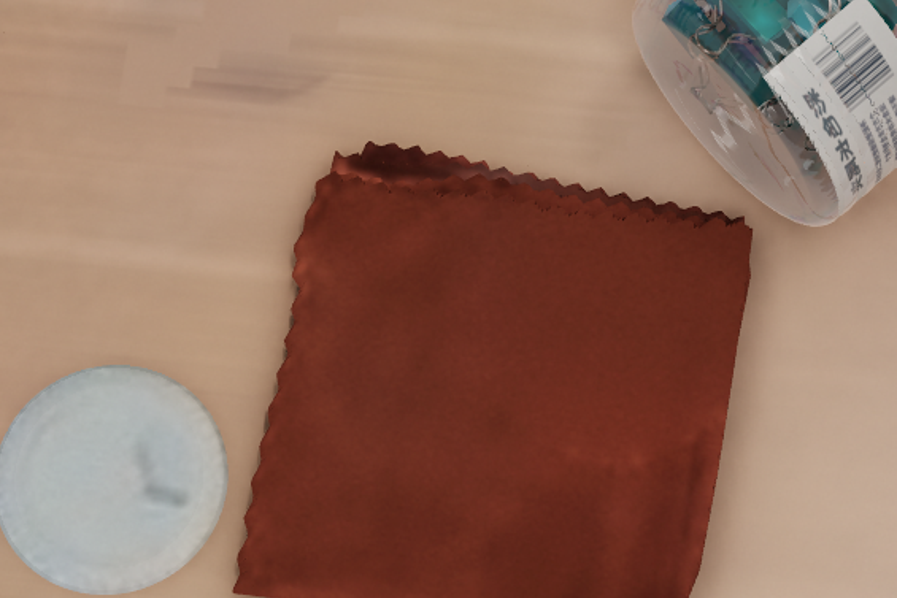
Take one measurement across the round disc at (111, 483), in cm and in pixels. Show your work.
Real size ≈ 7.8 cm
Edges: (111, 364), (111, 594)
Size in pixels = 594 - 364 = 230 px
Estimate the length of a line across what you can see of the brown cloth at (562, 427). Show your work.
Real size ≈ 14.7 cm
Edges: (281, 366), (719, 462)
Size in pixels = sqrt((719 - 281)^2 + (462 - 366)^2) = 448 px
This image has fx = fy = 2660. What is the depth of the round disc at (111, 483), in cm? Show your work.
Depth = focal length * real size / size in pixels = 2660 * 7.8 / 230 = 90.2 cm
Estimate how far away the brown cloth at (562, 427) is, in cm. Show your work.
Depth = focal length * real size / size in pixels = 2660 * 14.7 / 448 = 87.3 cm
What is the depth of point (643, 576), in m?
0.847
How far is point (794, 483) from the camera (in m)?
0.861
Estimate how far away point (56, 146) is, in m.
0.919
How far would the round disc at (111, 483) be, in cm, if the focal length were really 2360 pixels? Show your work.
Depth = focal length * real size / size in pixels = 2360 * 7.8 / 230 = 80.0 cm
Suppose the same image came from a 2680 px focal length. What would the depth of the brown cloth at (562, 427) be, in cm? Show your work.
Depth = focal length * real size / size in pixels = 2680 * 14.7 / 448 = 87.9 cm
